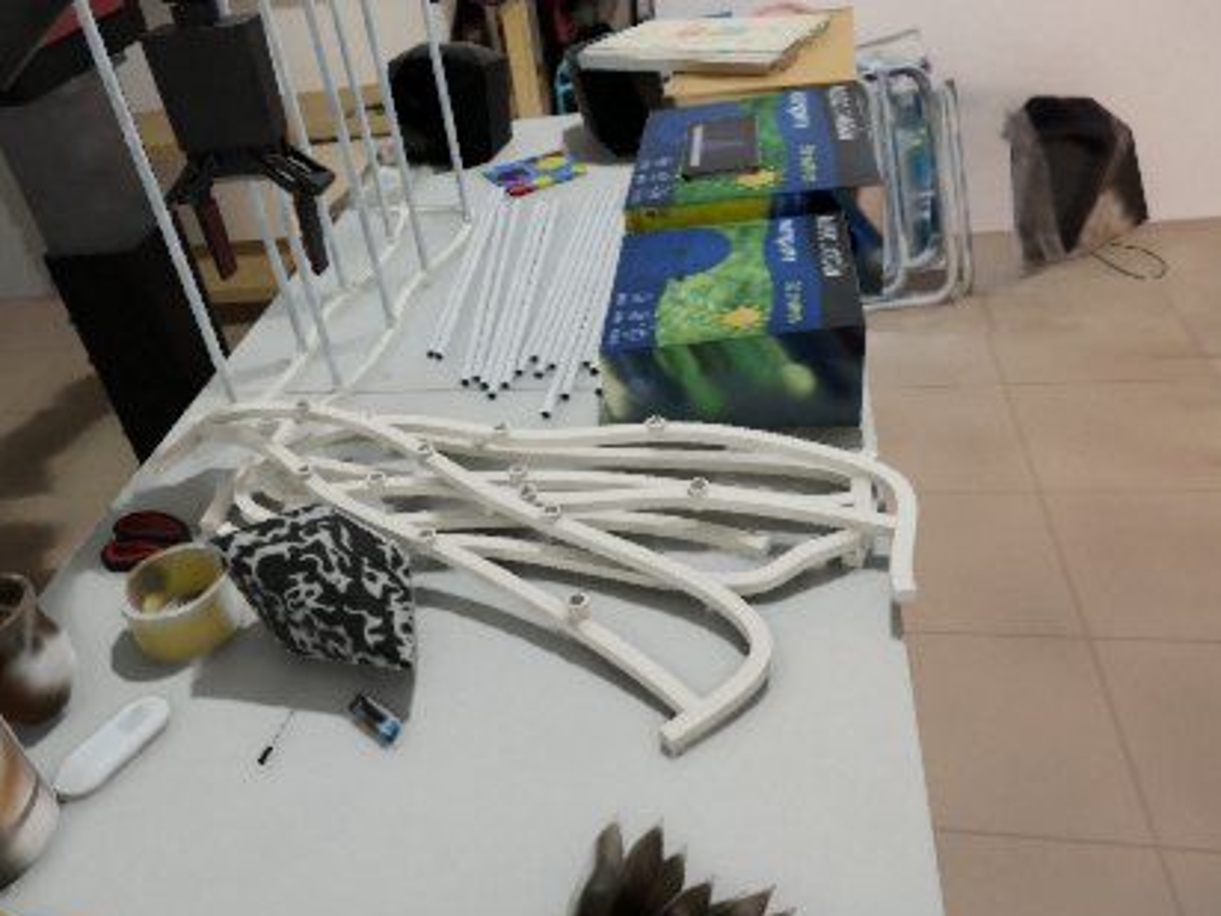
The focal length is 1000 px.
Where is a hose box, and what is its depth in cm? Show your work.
Position in the image: (733, 300)
Edges: (601, 331), (864, 317)
Apparent span = sqrt((864 - 601)^2 + (331 - 317)^2) = 263 px
Actual span: about 23.1 cm
Depth = focal length * actual span / apparent span = 1000 * 23.1 / 263 = 87.8 cm
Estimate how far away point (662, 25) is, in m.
1.53
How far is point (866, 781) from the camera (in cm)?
61.4
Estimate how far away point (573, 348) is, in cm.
108.4
